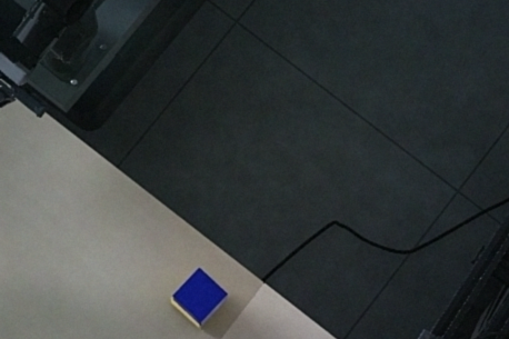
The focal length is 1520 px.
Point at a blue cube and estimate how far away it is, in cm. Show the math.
Location: (208, 293)
Endpoints: (185, 312), (214, 281)
Apparent size = √((214 − 185)² + (312 − 281)²) = 42 px
True size ≈ 6.5 cm
Depth = focal length × true size / apparent size = 1520 × 6.5 / 42 = 235.2 cm
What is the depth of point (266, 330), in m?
2.427
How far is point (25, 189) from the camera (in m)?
2.447
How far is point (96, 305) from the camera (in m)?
2.421
